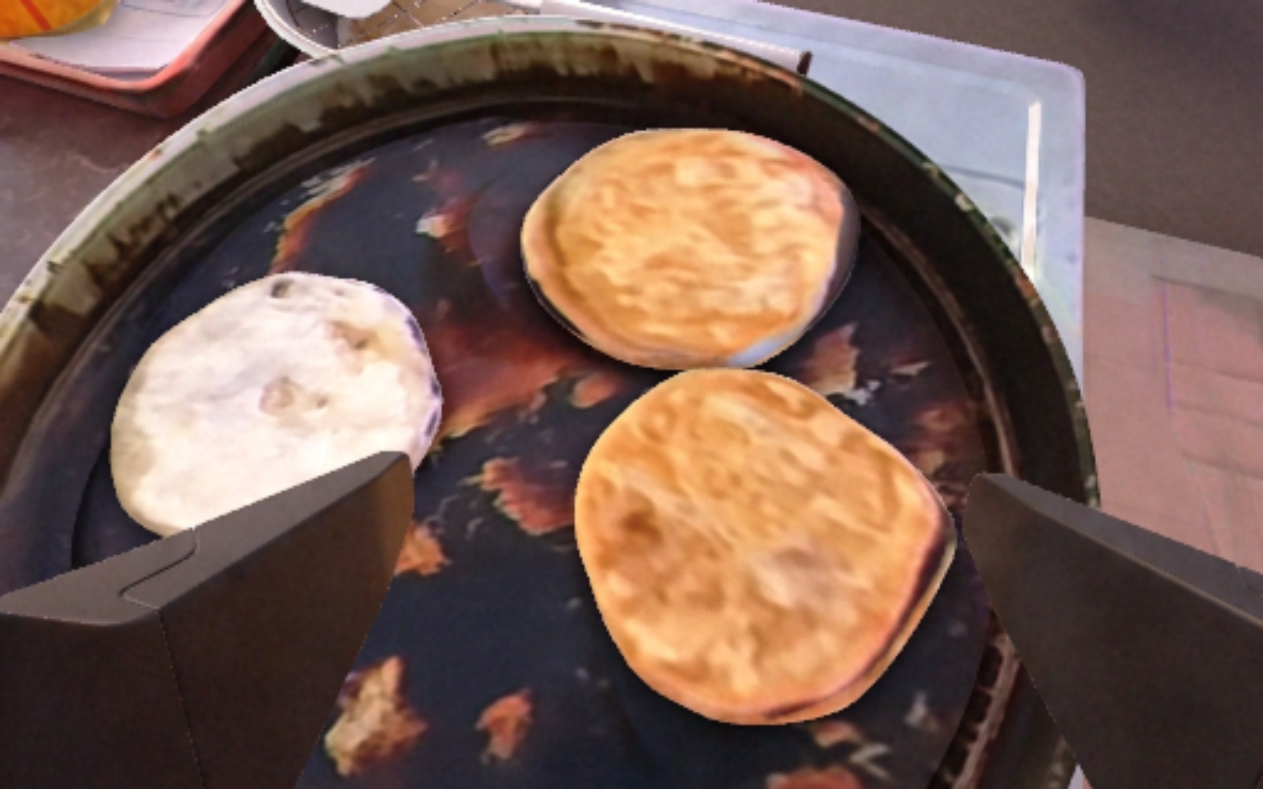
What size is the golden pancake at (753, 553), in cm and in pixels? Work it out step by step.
Physical size ≈ 17.7 cm
Endpoints: (594, 443), (897, 653)
Size in the image = √((897 − 594)² + (653 − 443)²) = 369 px
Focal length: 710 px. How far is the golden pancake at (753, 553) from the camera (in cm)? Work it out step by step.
Distance = focal length × physical size / size in the image = 710 × 17.7 / 369 = 34.1 cm
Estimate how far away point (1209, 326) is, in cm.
134.7
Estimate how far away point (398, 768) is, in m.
0.32
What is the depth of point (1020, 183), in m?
0.52
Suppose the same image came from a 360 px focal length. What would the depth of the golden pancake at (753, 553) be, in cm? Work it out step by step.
Distance = focal length × physical size / size in the image = 360 × 17.7 / 369 = 17.3 cm
